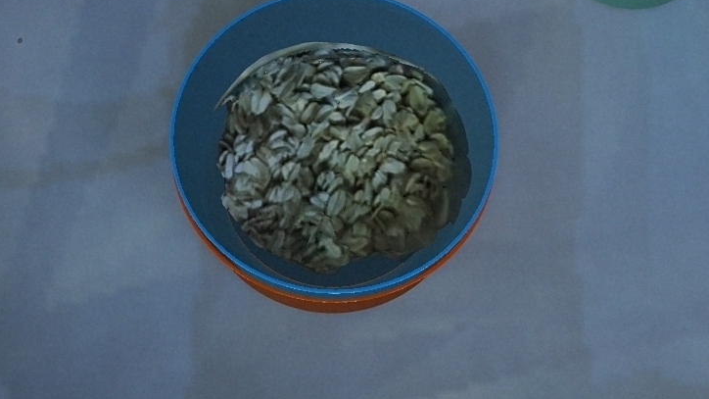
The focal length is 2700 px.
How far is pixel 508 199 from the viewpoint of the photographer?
1.032m

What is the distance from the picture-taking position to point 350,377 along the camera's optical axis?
1.006m

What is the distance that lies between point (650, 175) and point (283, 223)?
0.146 metres

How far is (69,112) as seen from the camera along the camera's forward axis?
1.043 metres

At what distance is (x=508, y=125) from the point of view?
1.044m

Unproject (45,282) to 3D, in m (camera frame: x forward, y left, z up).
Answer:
(1.018, 0.116, -0.031)

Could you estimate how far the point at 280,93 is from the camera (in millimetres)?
1014

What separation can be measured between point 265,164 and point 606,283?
0.137 m

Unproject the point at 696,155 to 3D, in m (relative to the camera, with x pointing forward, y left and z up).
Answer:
(1.042, -0.132, 0.017)

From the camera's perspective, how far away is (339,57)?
3.347ft

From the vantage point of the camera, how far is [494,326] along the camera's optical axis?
101.4cm

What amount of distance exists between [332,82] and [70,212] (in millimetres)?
111

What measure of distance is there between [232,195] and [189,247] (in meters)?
0.031

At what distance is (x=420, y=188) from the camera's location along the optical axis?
99.9 cm

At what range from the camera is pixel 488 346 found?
3.318ft

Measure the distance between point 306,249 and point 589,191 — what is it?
0.384 ft

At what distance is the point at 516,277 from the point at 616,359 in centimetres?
4.9

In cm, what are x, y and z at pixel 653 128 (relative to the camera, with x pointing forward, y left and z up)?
(104.6, -11.6, 2.7)
